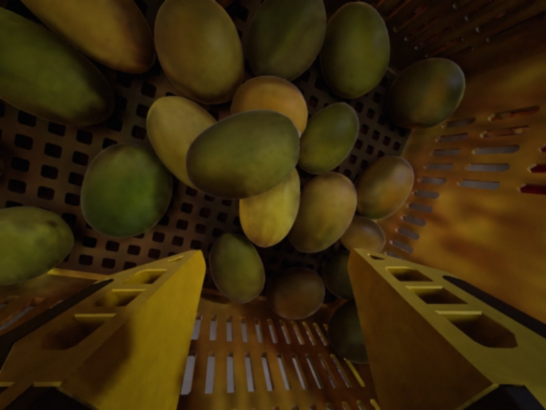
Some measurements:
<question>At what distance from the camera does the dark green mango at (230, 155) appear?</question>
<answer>Roughly 0.104 metres</answer>
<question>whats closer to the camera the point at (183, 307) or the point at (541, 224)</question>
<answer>The point at (183, 307)</answer>
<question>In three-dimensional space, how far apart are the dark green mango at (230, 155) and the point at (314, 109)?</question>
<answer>Roughly 0.143 metres</answer>
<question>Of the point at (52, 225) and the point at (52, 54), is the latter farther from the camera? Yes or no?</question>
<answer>No</answer>
